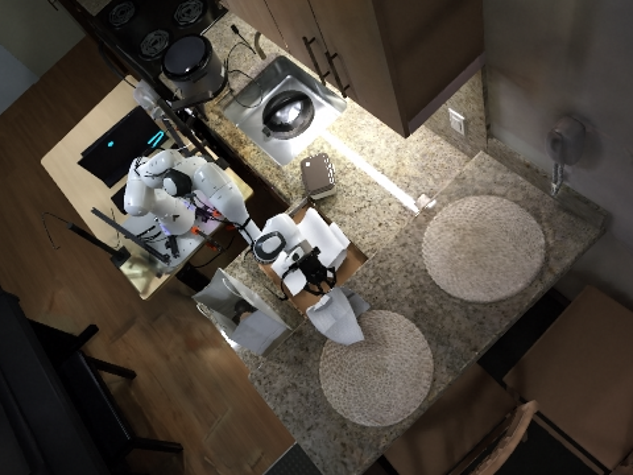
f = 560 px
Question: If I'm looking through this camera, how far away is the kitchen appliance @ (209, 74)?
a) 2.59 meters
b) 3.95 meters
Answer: a

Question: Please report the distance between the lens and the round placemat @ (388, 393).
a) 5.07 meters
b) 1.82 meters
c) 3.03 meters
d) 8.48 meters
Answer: b

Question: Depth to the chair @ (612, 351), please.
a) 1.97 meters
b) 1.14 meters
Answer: a

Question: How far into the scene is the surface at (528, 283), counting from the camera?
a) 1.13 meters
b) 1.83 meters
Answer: b

